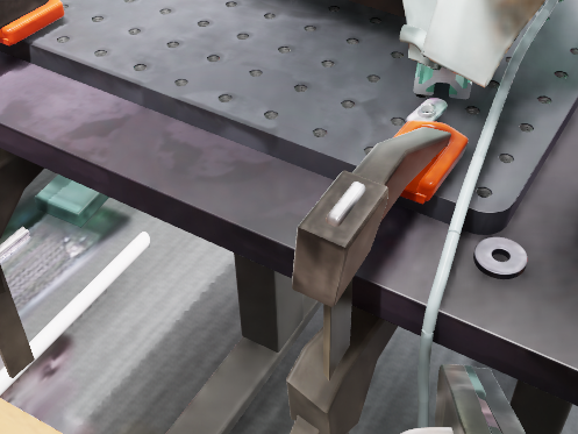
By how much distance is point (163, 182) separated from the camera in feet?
1.065

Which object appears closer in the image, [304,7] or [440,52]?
[440,52]

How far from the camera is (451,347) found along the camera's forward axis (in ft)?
0.912

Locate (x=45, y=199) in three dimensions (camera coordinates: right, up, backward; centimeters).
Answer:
(-49.0, 3.5, -154.3)

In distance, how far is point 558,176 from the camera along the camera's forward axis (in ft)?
1.059

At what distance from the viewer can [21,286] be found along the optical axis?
1424 mm

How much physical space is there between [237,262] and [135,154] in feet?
2.444

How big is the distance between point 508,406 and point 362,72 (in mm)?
246

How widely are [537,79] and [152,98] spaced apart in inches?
7.25

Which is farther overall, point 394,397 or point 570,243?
point 394,397

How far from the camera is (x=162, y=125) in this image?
0.355m

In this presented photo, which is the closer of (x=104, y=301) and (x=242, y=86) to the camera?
(x=242, y=86)

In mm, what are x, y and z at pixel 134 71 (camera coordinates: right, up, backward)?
(-75, 70, -367)

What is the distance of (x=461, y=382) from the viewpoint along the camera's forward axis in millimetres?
152

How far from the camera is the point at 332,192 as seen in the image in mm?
252

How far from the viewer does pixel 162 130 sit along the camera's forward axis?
35.2 cm

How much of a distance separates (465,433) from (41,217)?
1531 mm

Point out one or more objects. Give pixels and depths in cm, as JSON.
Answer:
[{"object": "washer", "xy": [486, 254], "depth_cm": 28.4}]
